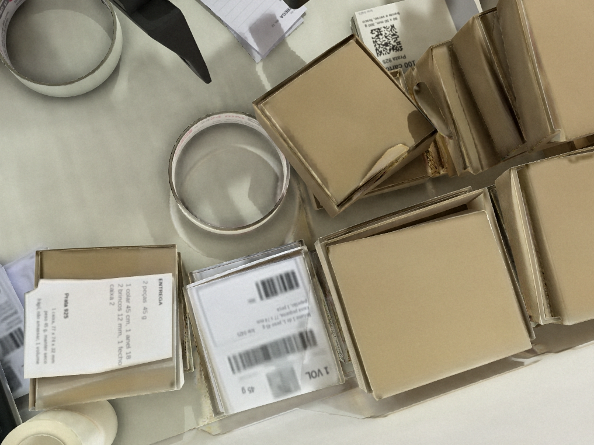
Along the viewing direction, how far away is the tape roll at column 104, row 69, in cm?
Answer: Approx. 45.7 centimeters
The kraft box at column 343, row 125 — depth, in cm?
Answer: Approx. 41.4 centimeters
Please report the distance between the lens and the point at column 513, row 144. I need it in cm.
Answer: Approx. 35.9 centimeters
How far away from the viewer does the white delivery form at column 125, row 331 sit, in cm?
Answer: Approx. 38.1 centimeters
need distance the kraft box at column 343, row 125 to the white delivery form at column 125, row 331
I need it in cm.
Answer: Approx. 17.5 centimeters
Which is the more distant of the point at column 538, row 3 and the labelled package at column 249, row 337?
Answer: The labelled package at column 249, row 337
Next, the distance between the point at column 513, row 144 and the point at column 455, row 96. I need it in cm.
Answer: Approx. 4.7 centimeters
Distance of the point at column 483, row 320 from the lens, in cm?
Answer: Approx. 31.1 centimeters
